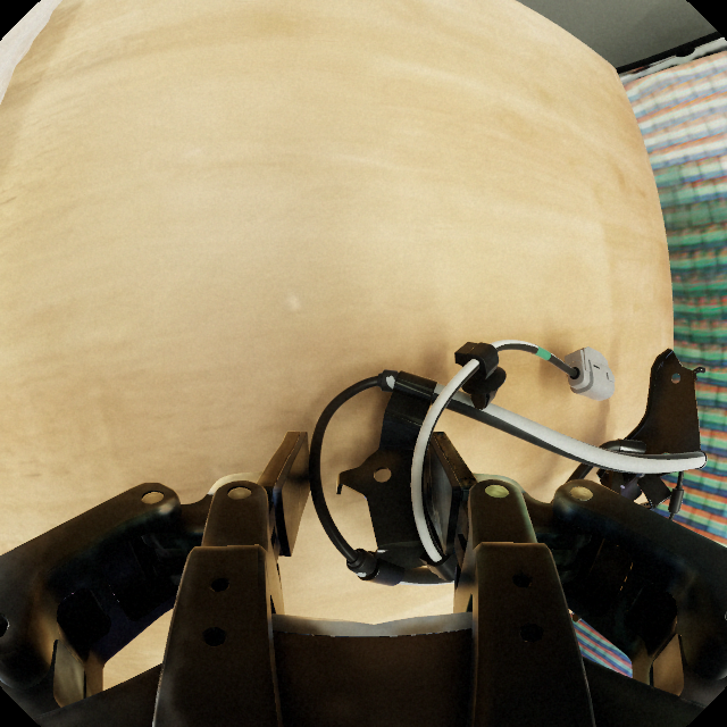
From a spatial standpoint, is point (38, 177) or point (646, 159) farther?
point (646, 159)

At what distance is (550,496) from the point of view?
0.612 feet

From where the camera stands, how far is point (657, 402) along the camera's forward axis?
153mm

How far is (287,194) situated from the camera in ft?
0.390

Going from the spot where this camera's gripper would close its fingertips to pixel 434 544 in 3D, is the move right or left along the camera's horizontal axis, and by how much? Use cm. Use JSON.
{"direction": "right", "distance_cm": 2.0}

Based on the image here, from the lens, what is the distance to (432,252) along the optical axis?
0.141 meters

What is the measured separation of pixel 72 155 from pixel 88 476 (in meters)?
0.139

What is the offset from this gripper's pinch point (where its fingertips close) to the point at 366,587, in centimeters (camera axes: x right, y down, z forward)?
(0.1, 8.5, 3.9)

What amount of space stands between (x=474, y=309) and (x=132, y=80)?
0.200m

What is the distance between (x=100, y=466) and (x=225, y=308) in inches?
3.38

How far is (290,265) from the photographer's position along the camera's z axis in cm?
12.3

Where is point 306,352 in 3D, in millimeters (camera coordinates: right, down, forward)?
(-22, -4, 128)

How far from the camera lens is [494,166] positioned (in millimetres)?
149

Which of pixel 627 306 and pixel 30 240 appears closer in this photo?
pixel 30 240

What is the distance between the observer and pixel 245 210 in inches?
4.51

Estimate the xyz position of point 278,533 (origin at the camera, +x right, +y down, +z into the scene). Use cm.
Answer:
(-2.0, 4.1, 7.2)

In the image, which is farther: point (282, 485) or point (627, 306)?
point (627, 306)

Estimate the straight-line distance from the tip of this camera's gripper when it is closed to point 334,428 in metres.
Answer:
0.029

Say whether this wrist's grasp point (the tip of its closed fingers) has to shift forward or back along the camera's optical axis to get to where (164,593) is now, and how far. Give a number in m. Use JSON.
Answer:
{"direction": "back", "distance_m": 0.057}

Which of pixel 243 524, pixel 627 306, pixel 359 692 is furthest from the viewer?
pixel 627 306

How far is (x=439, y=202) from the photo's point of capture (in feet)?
0.460

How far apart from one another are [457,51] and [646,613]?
0.857 ft

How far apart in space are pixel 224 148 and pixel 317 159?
0.129ft

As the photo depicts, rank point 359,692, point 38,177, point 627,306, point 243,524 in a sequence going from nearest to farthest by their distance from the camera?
point 359,692, point 243,524, point 38,177, point 627,306

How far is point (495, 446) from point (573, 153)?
207mm

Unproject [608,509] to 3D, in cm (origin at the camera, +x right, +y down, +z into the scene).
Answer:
(4.8, 2.9, 4.9)

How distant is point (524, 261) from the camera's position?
159 millimetres
